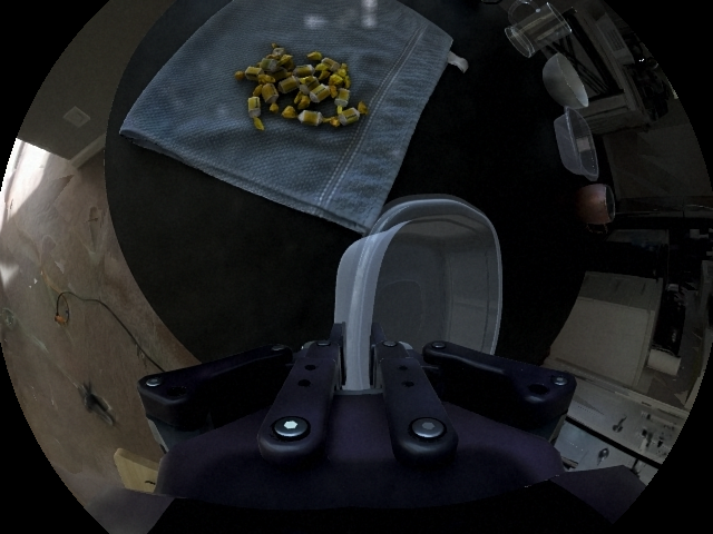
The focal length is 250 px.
Should you shift left or right to be lined up with the yellow candy at pixel (253, 107)?
A. left
B. right
A
how far forward along the tool axis is the yellow candy at pixel (253, 107) relative to the finger tips
A. 11 cm
B. 8 cm
B
Relative to the claw's center line in the wrist camera, how far up or down is the yellow candy at pixel (253, 107)?
A. down 20 cm
B. up 20 cm
B
